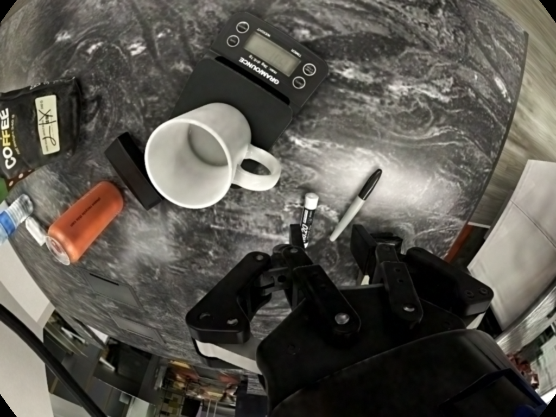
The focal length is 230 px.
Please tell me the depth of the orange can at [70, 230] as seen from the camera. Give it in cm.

22.5

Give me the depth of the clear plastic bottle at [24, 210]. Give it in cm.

34.7

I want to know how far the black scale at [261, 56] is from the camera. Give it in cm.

21.8

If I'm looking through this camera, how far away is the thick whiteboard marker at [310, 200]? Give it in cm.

31.0

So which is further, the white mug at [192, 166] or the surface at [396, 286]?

white mug at [192, 166]

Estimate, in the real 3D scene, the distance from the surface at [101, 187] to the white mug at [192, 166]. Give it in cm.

20.8

